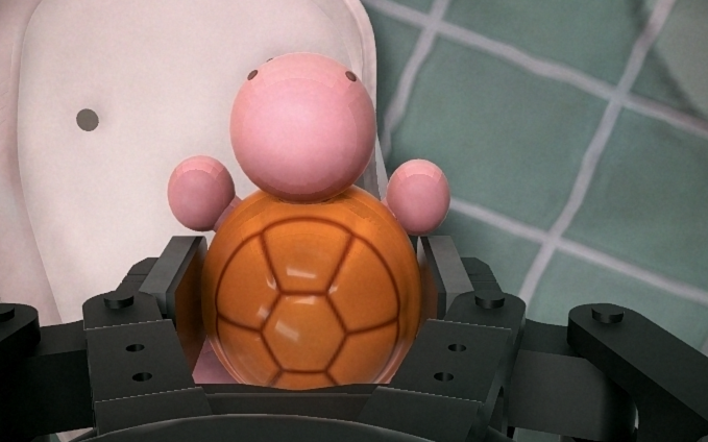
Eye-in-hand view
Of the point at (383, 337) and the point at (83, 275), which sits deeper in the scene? point at (83, 275)
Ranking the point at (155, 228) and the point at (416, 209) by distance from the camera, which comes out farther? point at (155, 228)
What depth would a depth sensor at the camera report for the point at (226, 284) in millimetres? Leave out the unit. 171
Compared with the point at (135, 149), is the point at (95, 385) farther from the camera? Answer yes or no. No.
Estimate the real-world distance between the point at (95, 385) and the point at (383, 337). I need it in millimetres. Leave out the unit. 74
